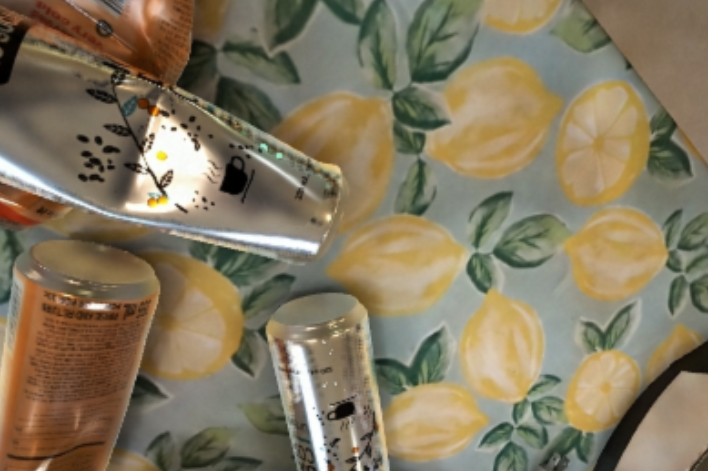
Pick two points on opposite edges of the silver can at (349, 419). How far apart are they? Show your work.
Physical size ≈ 5.4 cm
Edge pixels: (289, 433), (382, 412)
Size in the image = √((382 − 289)² + (433 − 412)²) = 95 px
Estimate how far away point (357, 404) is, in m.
0.240
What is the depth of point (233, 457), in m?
0.289
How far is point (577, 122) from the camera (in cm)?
28.0
